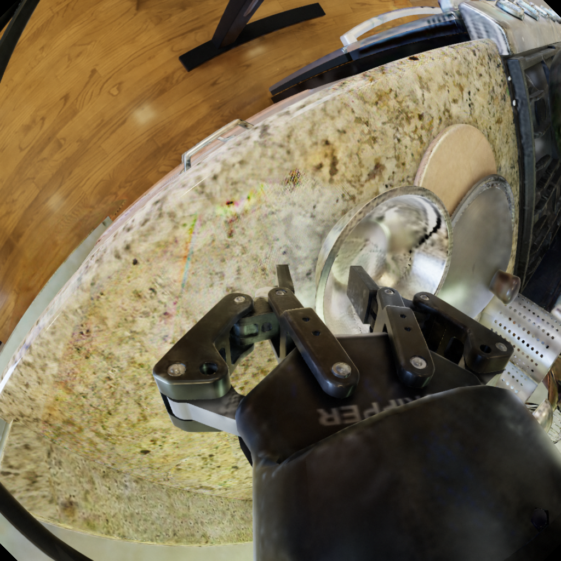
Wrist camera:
Tell me how far into the scene the spot at (326, 172) sits, measured from the camera. (in m) Roughly is fine.
0.18 m
Between the spot at (228, 397) and the oven door at (439, 28), which is nearer the lens?
the spot at (228, 397)
How far is the spot at (155, 219) from me, looking through this camera in m? Roughly is fine.
0.15 m
What's the distance to the spot at (58, 381) from the camera position in m? Roughly is fine.
0.17 m
